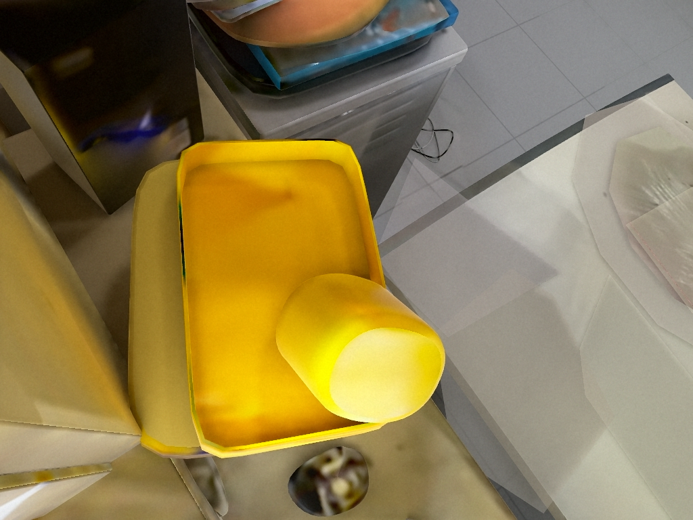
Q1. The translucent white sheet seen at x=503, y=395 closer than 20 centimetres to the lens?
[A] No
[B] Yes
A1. A

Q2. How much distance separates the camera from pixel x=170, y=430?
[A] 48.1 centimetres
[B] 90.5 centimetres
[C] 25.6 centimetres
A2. C

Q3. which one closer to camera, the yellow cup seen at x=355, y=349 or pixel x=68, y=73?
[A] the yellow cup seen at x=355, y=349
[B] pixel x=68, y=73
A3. A

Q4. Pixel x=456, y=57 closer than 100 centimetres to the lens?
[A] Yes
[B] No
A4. A

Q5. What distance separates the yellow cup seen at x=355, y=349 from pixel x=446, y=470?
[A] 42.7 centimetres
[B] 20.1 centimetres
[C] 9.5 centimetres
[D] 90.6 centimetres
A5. B

